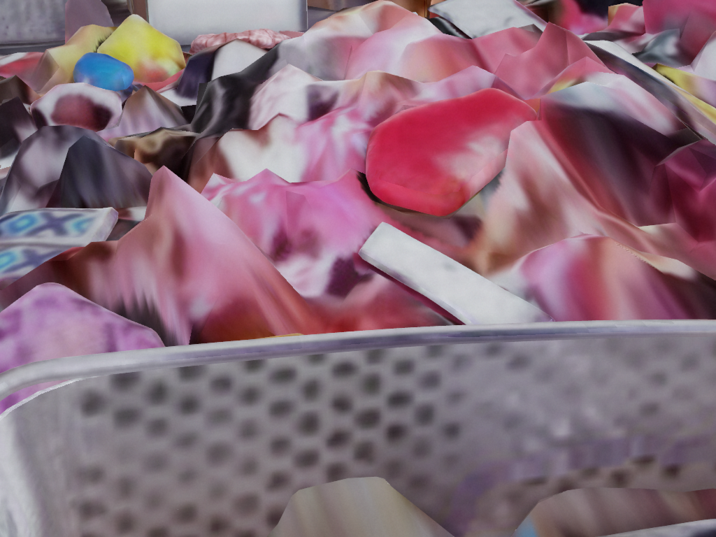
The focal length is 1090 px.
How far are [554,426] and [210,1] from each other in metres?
0.598

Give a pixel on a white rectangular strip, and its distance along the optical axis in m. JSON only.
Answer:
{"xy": [465, 304], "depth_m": 0.456}

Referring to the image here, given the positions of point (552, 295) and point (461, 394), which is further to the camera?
point (552, 295)

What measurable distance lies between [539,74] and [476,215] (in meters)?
0.138

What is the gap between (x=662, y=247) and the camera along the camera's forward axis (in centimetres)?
51.8

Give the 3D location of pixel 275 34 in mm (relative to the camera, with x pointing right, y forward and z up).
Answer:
(-58, 763, 164)

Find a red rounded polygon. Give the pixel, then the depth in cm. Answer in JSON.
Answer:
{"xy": [461, 139], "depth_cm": 50.9}

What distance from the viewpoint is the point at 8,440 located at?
1.035 feet

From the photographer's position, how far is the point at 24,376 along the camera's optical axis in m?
0.327

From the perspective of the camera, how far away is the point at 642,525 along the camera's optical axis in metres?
0.397

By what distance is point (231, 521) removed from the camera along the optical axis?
0.367 meters

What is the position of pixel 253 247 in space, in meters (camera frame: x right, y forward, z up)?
(-0.043, 0.450, 0.009)

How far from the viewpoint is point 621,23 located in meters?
0.791

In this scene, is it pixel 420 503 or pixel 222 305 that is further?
pixel 222 305

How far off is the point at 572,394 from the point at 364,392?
0.246 feet

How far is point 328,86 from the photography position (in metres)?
0.572

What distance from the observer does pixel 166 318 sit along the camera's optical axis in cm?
44.2

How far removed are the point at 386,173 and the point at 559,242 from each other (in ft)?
0.277
